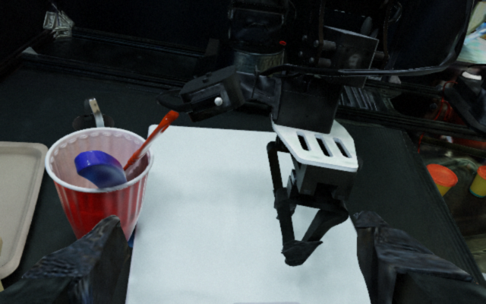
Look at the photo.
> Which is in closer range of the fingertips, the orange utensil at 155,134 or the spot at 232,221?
the orange utensil at 155,134
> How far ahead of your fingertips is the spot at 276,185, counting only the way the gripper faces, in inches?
8.6 inches
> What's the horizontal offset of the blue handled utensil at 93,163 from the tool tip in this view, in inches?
left by 4.4 inches
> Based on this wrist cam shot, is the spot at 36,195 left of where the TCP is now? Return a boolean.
true
